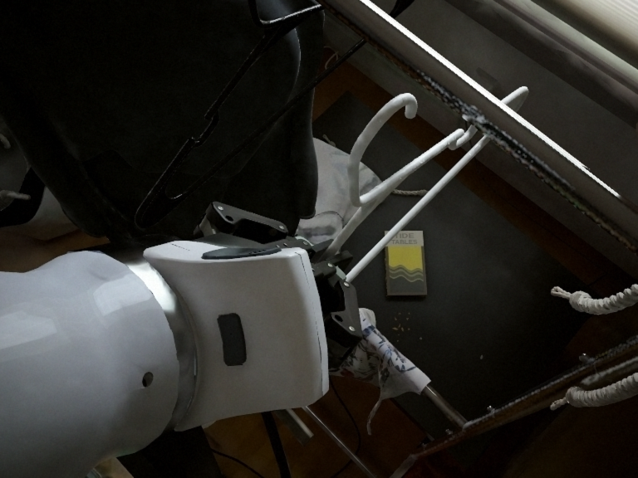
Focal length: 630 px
**Does the black clothes hanger at (147, 210) sit beyond the 1 foot mark from the camera? (yes/no)**
yes

**dist the clothes rack at (507, 129) to the black clothes hanger at (147, 210)? Reply in plain English.**
The clothes rack at (507, 129) and the black clothes hanger at (147, 210) sit about 1.2 feet from each other.

**Please compute the straight-line distance between the white clothes hanger at (382, 192) and the white patterned cloth at (381, 363). Reply in plain English.**
A string stretched from the white clothes hanger at (382, 192) to the white patterned cloth at (381, 363) would measure 2.7 feet.

**Tell me how far into the scene the white patterned cloth at (381, 363) sits, measured from the camera. Reply in plain English.**
The range from the camera to the white patterned cloth at (381, 363) is 4.0 feet.

**Would you say the white clothes hanger at (382, 192) lies more than 0.74 feet from where the camera is? (yes/no)**
yes

**What's the depth of the clothes rack at (507, 129) in this frame? Reply in plain English.**
By my estimate, the clothes rack at (507, 129) is 1.3 feet from the camera.

